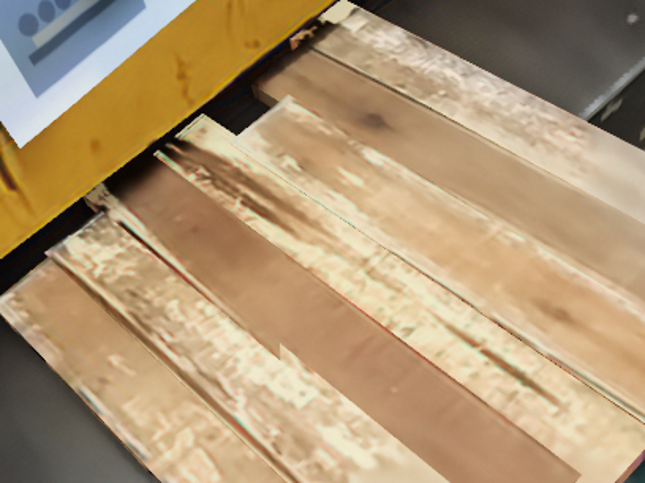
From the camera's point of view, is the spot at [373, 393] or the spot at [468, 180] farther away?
The spot at [468, 180]
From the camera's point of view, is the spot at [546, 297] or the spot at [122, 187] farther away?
The spot at [122, 187]
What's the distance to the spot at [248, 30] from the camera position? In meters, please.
0.642 m
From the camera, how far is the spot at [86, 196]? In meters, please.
0.651 m
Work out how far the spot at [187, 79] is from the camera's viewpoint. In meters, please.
0.625 m
